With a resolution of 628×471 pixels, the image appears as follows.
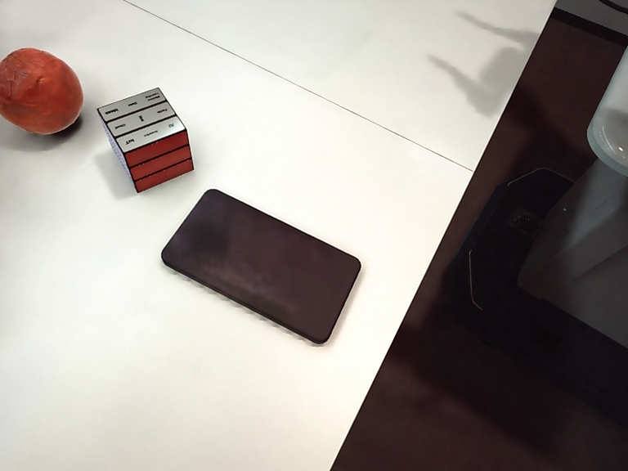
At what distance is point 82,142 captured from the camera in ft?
1.52

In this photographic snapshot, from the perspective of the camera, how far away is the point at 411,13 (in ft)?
2.04

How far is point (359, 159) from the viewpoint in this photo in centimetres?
49.1

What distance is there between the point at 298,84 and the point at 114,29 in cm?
22.3

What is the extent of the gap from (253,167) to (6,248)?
22.4cm

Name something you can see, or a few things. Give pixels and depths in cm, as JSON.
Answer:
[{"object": "black phone", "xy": [277, 258], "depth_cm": 41.3}, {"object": "puzzle cube", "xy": [158, 145], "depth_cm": 40.6}, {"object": "red orange fruit", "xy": [51, 85], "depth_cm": 41.6}]

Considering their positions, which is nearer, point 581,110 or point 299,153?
point 299,153

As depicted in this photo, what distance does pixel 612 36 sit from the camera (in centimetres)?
188.5

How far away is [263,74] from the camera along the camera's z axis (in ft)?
1.76

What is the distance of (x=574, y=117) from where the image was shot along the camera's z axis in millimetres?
1663

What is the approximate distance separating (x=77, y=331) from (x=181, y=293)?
0.08 metres

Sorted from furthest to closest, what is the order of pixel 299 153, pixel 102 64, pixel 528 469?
pixel 528 469
pixel 102 64
pixel 299 153

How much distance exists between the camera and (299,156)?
484 millimetres

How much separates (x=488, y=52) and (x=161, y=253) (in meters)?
0.47

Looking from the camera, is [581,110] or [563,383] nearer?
[563,383]

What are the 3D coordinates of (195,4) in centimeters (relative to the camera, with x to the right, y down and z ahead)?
(-14.5, -28.2, 58.2)

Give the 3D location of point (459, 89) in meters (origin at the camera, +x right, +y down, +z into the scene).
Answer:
(0.171, -0.171, 0.559)

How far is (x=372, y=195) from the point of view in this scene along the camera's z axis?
0.47 meters
